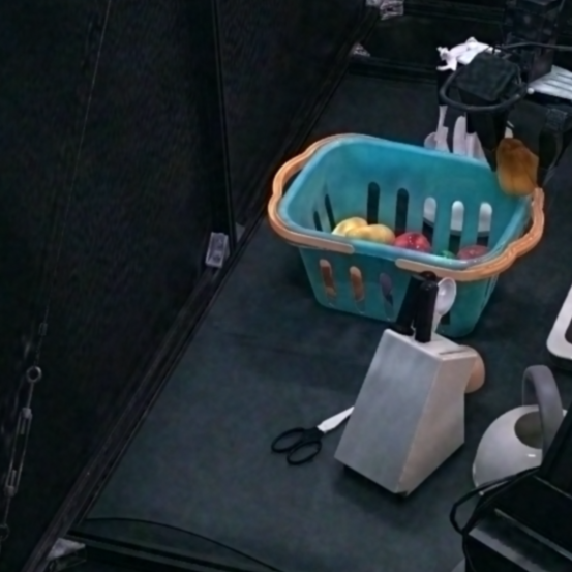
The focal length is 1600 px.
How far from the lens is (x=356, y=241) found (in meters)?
1.581

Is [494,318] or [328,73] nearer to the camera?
[494,318]

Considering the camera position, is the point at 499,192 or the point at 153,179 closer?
the point at 153,179

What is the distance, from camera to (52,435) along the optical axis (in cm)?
143.7

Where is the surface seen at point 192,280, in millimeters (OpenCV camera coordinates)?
(-101, -6, 1733)

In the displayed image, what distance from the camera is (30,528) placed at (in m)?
1.430

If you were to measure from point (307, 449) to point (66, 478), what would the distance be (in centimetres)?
23.1

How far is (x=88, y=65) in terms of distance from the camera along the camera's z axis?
1.370 meters

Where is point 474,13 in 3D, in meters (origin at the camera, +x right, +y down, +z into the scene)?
(0.255, -0.369, 2.153)

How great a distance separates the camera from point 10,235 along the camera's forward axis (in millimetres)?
1288

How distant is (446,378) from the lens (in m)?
1.451

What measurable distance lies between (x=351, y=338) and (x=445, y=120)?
1.409ft

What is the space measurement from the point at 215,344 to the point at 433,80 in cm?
56.4

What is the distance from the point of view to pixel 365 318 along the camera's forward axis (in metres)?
1.690

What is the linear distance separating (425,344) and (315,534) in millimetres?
199

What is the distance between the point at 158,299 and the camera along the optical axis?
1630mm

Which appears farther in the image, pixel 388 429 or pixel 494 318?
pixel 494 318
